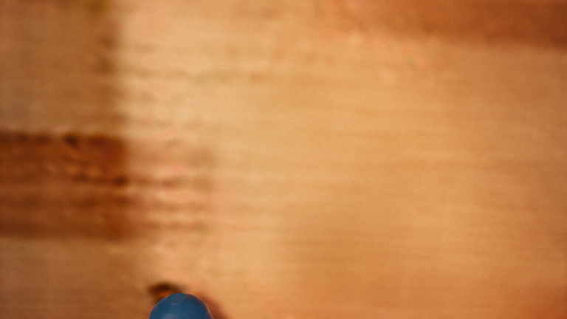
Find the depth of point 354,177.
6.0 inches

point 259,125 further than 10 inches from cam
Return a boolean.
false

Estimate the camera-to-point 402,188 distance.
6.1 inches

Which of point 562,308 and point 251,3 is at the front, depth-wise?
point 251,3

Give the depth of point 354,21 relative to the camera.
5.4 inches

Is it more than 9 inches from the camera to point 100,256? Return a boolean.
false

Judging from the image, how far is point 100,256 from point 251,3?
3.1 inches

